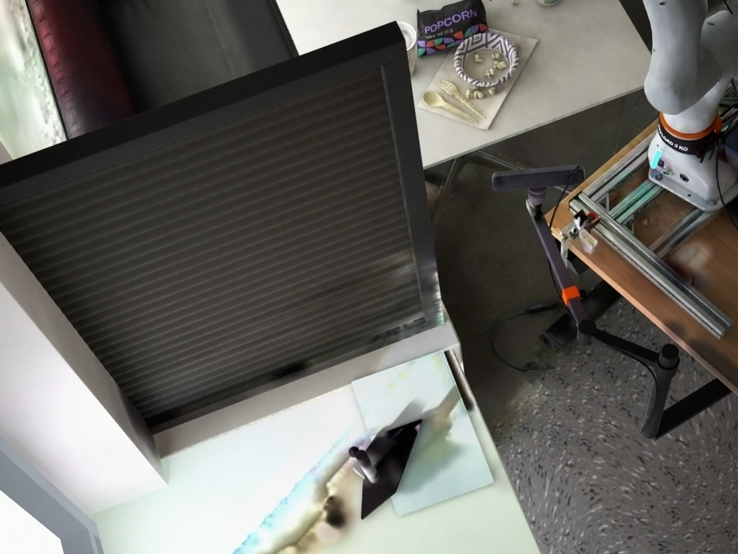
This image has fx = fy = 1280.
How far off is the cream spoon at pixel column 433, row 98 from whoever took this picture? Roughly is fine.
about 3.0 m
Identify whichever of point column 727, row 86 and the black popcorn bag at pixel column 437, row 32 lies farther from the camera.
the black popcorn bag at pixel column 437, row 32
Distance of point column 715, row 86 from camera < 1.3 m?
no
is point column 575, row 516 nearer to camera compared to point column 402, row 432
no
Let me know the depth of point column 494, row 135. Roughly is fine.
about 3.0 m
Point column 86, row 64 is less than 6 m from camera, true?
yes
Depth to point column 445, row 30, please. Roughly is fine.
about 3.1 m
what's the real distance point column 715, row 86 to the black popcorn bag at pixel column 437, row 32
Roughly is fine.
about 0.7 m
